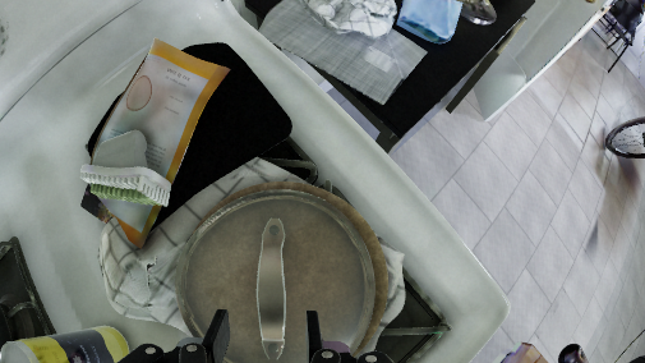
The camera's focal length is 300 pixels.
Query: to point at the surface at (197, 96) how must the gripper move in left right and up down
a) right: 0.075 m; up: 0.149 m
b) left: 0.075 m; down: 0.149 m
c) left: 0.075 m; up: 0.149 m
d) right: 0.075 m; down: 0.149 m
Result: c
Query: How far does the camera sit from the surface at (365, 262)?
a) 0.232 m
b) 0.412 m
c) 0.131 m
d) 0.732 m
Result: a
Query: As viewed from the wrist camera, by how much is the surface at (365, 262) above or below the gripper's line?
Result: Up: 0.008 m
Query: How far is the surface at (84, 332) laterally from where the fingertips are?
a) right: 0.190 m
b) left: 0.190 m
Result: b
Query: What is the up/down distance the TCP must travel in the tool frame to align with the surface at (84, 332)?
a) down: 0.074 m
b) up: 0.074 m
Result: a
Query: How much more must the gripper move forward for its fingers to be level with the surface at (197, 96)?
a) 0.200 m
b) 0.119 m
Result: b
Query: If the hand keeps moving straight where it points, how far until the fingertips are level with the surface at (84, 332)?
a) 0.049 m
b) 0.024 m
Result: a
